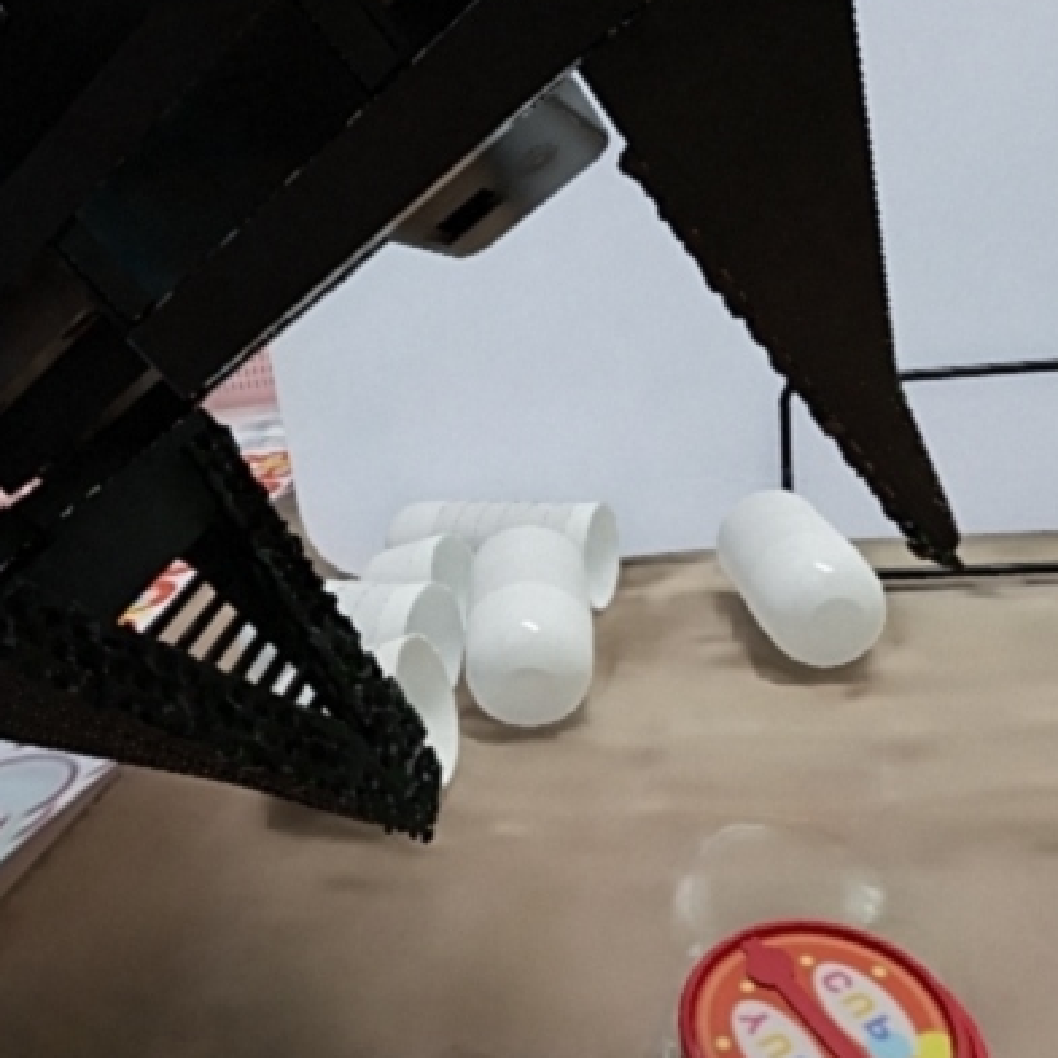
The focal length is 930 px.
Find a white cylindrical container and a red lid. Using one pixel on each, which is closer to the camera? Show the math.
White cylindrical container: at (846, 615), depth ≈ 31.3 cm
Red lid: at (841, 1018), depth ≈ 16.8 cm
Comparison: 16.8 < 31.3
Answer: red lid
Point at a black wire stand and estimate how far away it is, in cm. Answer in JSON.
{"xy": [938, 372], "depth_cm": 40.8}
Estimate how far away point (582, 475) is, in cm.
44.3
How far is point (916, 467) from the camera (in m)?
0.10
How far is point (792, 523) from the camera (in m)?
0.35
